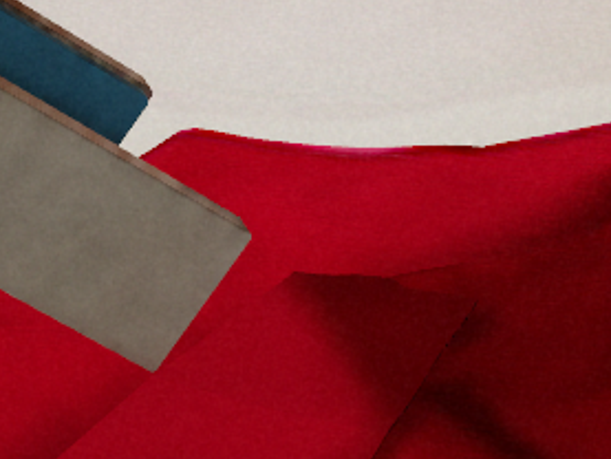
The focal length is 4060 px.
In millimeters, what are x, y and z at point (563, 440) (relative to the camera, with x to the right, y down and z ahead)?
(39, 32, 608)

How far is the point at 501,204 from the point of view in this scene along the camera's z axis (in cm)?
71.8

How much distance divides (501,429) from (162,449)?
0.180 ft

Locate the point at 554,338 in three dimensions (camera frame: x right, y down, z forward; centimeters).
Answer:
(3.9, 1.7, 63.9)

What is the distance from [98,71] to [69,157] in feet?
0.168

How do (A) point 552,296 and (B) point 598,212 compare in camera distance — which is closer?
(A) point 552,296

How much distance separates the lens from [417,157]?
745 millimetres

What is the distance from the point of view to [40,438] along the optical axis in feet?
2.180

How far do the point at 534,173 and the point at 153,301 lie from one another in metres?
0.212

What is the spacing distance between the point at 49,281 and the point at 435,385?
0.421 feet

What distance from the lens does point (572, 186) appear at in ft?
2.347

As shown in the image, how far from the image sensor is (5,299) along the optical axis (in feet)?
2.295

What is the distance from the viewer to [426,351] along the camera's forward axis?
642 mm

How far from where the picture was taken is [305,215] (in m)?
0.721

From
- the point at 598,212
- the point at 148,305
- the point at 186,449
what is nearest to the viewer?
the point at 148,305

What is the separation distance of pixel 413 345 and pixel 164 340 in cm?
12.3

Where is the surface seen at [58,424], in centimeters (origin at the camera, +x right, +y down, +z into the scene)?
(-4.1, 3.2, 66.7)

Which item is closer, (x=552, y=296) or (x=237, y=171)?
(x=552, y=296)

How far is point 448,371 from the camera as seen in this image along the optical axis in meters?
0.637

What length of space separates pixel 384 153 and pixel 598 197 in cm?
5.4

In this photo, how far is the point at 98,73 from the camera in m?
0.562

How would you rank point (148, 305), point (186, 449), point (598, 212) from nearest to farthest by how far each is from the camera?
1. point (148, 305)
2. point (186, 449)
3. point (598, 212)

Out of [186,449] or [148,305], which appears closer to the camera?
[148,305]
